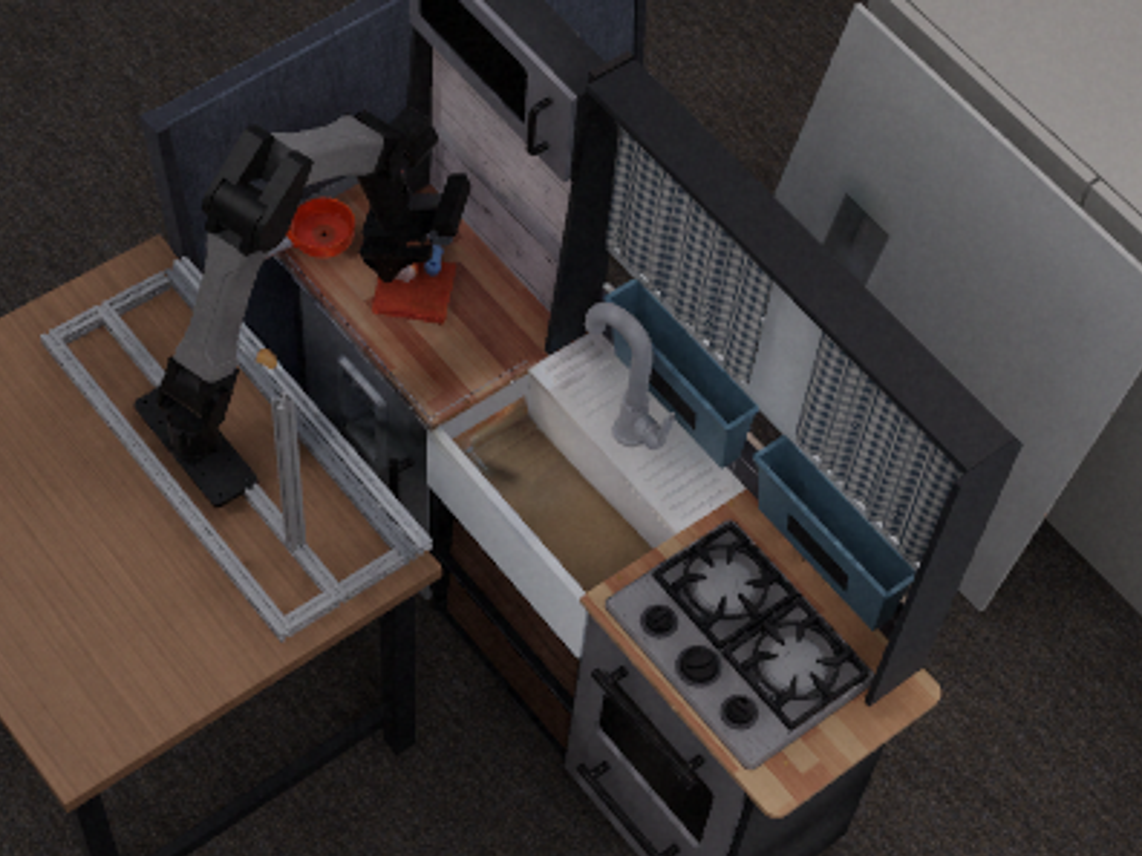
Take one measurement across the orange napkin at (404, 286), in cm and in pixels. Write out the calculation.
True size ≈ 10.0 cm
Opposite edges: (378, 282), (449, 294)
Size in pixels = √((449 − 378)² + (294 − 282)²) = 72 px
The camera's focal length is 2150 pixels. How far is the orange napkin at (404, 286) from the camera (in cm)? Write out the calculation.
Depth = focal length × true size ÷ size in pixels = 2150 × 10.0 ÷ 72 = 298.6 cm
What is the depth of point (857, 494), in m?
2.635
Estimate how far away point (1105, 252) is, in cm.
298.0
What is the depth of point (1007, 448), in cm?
232.5
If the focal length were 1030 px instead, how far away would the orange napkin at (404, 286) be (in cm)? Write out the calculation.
Depth = focal length × true size ÷ size in pixels = 1030 × 10.0 ÷ 72 = 143.1 cm
